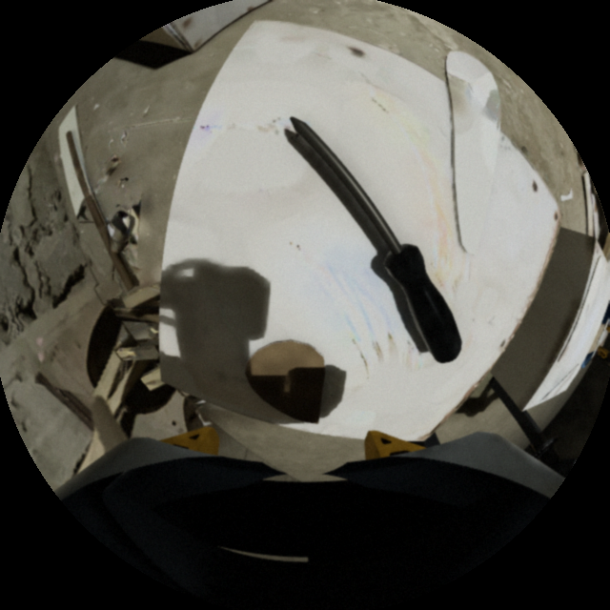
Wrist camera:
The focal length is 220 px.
the spot at (189,183) vs the small scraps at (119,234), which is further away
Answer in JSON.
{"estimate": "small scraps at (119,234)"}
From this vantage point, how far off is the black handled screwdriver at (410,277)? Use cm. Answer in JSON.
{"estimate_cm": 9.9}
Do you think the wooden slats at (138,296) or the spot at (186,168) is closer to the camera? Answer in JSON.
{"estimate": "spot at (186,168)"}
Distance from camera: which is greater, the spot at (268,172) or the dark brown teardrop panel at (287,364)? Answer in JSON.
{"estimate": "dark brown teardrop panel at (287,364)"}
checking depth order, the spot at (148,351) or the spot at (340,189) nearer the camera? Answer in JSON.
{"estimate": "spot at (340,189)"}
Tell me the distance between the camera and the spot at (434,333). Use cm. Answer in JSON.
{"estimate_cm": 11.1}
What's the range from the camera to the spot at (289,189)? Use cm. Answer in JSON.
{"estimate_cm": 10.0}
